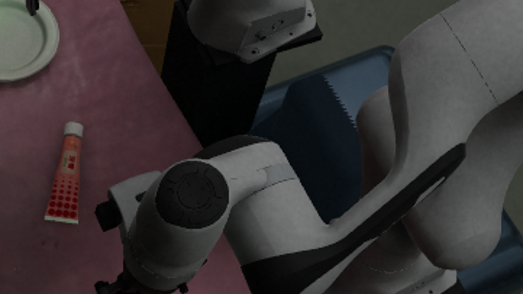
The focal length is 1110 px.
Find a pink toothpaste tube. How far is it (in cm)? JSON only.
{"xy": [64, 196], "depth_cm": 169.7}
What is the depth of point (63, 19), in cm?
188.0
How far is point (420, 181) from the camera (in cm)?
108.0
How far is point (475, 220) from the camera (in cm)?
132.6
